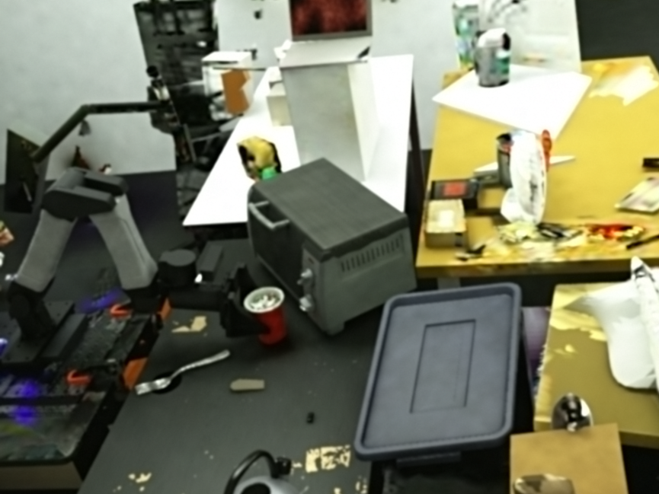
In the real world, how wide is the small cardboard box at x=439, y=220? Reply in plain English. 0.10 m wide.
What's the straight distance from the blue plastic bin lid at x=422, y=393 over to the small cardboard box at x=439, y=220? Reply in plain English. Just about 0.61 m.
